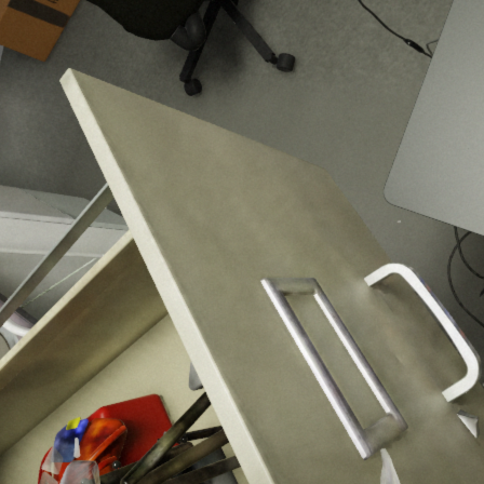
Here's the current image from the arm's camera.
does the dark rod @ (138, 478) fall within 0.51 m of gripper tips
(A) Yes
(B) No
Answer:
A
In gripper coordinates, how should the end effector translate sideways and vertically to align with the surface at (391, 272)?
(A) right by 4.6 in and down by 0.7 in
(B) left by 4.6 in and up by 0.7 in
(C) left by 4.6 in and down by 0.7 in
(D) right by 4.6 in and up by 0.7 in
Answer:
A
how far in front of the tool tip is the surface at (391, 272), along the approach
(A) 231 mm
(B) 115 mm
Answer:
A
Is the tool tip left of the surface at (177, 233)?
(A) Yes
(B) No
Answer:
B
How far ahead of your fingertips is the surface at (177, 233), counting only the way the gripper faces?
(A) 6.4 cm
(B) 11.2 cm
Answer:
B
